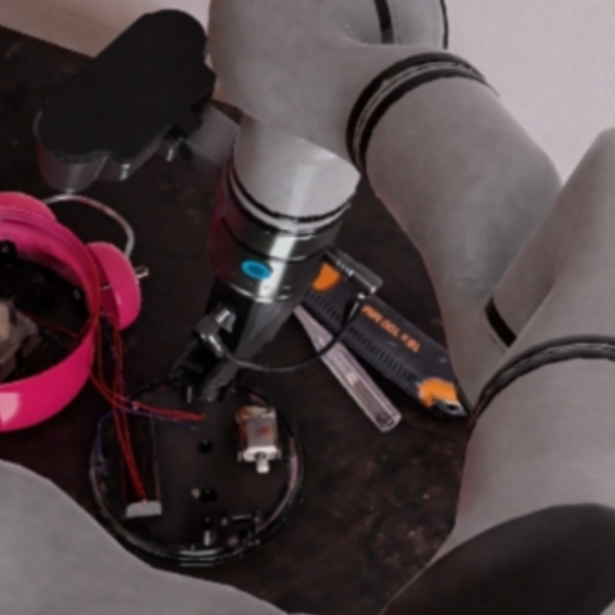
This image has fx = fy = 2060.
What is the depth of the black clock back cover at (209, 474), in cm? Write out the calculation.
Real size ≈ 11.8 cm
Endpoints: (100, 421), (292, 516)
Apparent size = sqrt((292 - 100)^2 + (516 - 421)^2) = 214 px
Depth = focal length * real size / apparent size = 2060 * 11.8 / 214 = 113.6 cm
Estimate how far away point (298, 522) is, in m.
1.114
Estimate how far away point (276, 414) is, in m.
1.144
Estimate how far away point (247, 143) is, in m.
0.880
